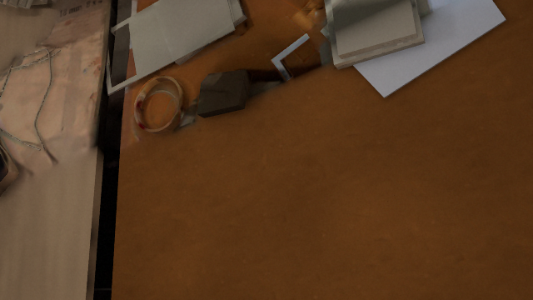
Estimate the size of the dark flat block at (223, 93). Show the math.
Physical size ≈ 7.3 cm
Opposite edges: (199, 96), (248, 90)
Size in the image = √((248 - 199)² + (96 - 90)²) = 49 px
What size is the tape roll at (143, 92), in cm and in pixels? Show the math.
Physical size ≈ 9.0 cm
Opposite edges: (144, 130), (175, 79)
Size in the image = √((175 - 144)² + (130 - 79)²) = 60 px
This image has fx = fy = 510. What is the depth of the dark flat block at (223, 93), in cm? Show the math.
Depth = focal length · physical size / size in the image = 510 · 7.3 / 49 = 76.0 cm
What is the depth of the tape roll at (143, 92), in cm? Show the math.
Depth = focal length · physical size / size in the image = 510 · 9.0 / 60 = 76.5 cm
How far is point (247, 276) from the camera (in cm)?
65.3
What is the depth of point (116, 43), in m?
2.107
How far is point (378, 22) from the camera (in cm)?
61.9
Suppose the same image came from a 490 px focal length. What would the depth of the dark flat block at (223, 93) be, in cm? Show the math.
Depth = focal length · physical size / size in the image = 490 · 7.3 / 49 = 73.0 cm
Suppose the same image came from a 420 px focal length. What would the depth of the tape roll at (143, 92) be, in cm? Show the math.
Depth = focal length · physical size / size in the image = 420 · 9.0 / 60 = 63.0 cm
